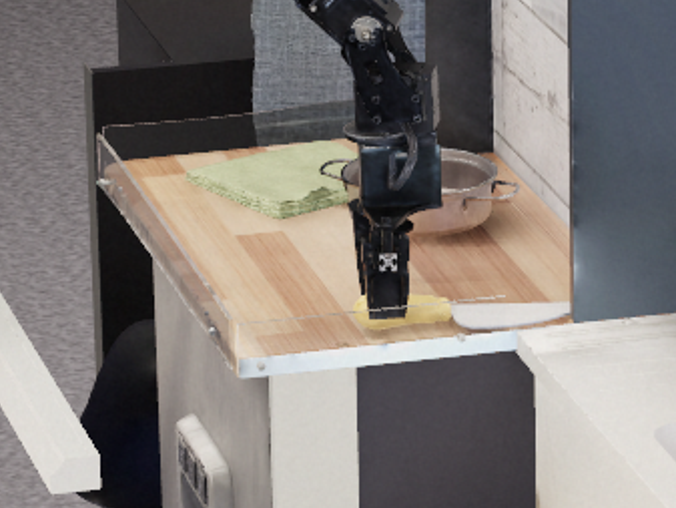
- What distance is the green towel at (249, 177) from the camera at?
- 3.19m
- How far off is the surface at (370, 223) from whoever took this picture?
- 2.94m
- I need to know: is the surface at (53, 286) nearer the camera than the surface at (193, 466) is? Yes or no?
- no
